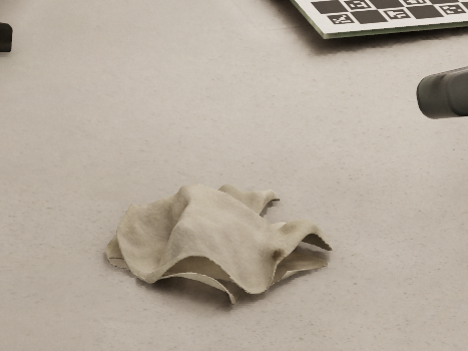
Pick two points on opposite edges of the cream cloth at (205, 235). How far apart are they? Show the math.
Physical size ≈ 17.9 cm
Opposite edges: (124, 214), (325, 266)
Size in pixels = √((325 - 124)² + (266 - 214)²) = 208 px
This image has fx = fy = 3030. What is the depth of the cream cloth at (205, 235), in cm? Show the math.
Distance from the camera = focal length × physical size / size in pixels = 3030 × 17.9 / 208 = 260.8 cm
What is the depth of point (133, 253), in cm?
259.4
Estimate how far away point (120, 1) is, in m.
3.078
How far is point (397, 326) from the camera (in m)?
2.504
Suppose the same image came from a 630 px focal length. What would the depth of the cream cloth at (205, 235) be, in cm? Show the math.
Distance from the camera = focal length × physical size / size in pixels = 630 × 17.9 / 208 = 54.2 cm
